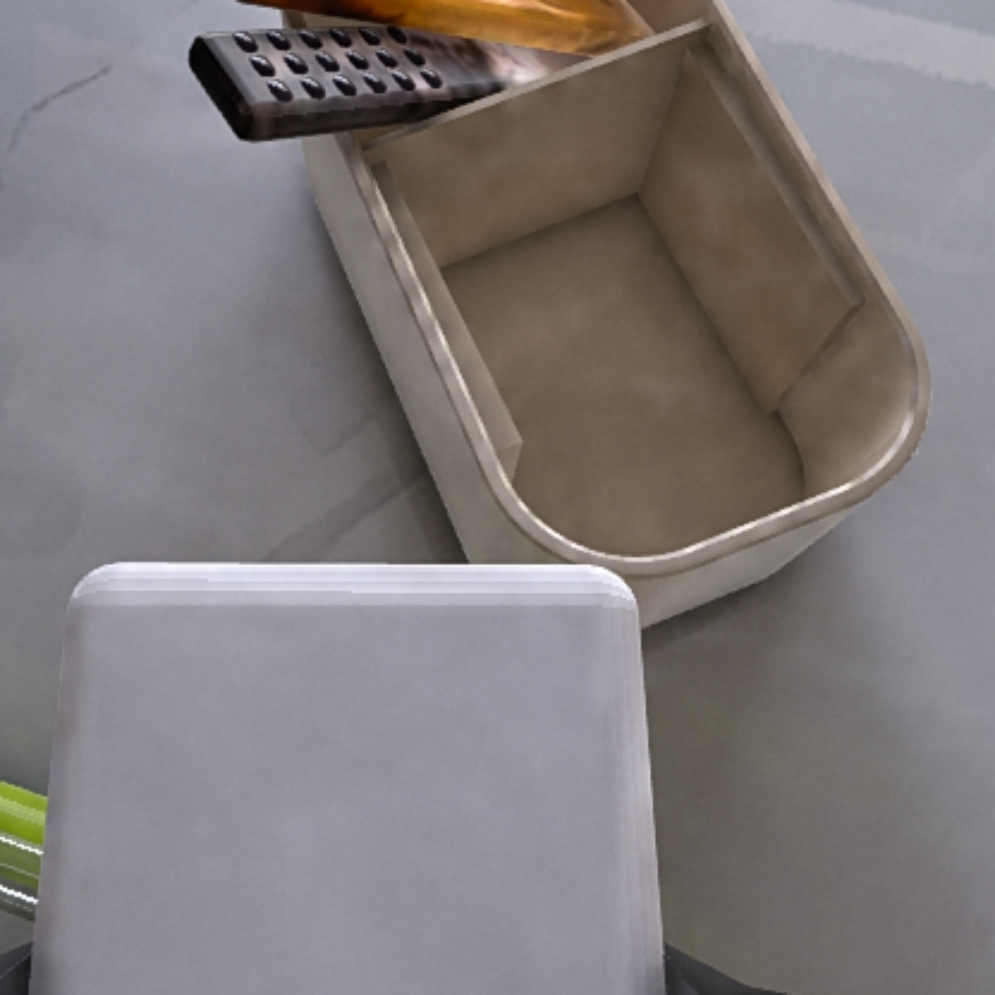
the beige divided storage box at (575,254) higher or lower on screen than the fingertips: higher
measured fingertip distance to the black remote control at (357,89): 8.4 inches
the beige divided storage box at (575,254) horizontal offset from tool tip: right by 2.9 inches
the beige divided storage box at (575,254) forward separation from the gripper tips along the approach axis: 9.0 inches
